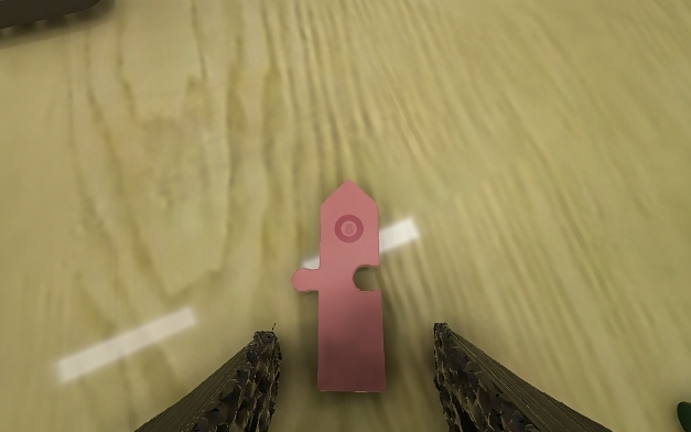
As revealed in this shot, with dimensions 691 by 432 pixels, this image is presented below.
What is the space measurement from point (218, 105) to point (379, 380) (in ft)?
0.405

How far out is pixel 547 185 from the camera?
112 mm

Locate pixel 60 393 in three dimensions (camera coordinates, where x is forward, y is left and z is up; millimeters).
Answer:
(93, 92, -57)

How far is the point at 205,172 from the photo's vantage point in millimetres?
115

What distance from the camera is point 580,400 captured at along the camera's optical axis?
0.090 metres

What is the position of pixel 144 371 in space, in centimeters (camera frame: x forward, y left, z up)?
(9.4, 6.6, -5.1)

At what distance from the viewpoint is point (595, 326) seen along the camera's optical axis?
9.6 cm

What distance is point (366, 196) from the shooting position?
0.105 meters

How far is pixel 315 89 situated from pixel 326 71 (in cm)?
1.1

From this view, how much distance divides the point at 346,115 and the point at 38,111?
0.133m

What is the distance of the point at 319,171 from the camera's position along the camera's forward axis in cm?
11.5

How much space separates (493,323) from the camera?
0.097 meters

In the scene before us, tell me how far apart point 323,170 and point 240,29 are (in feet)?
0.278

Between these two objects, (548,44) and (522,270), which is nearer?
(522,270)

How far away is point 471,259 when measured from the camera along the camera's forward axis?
0.104m

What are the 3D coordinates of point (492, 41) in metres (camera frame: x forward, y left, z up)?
(0.133, -0.068, 0.081)

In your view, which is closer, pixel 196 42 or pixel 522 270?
pixel 522 270

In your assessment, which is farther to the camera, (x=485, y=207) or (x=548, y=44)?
(x=548, y=44)

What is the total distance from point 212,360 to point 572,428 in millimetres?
96

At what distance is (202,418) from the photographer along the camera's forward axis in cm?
5.0

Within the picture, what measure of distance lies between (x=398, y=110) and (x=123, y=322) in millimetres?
130
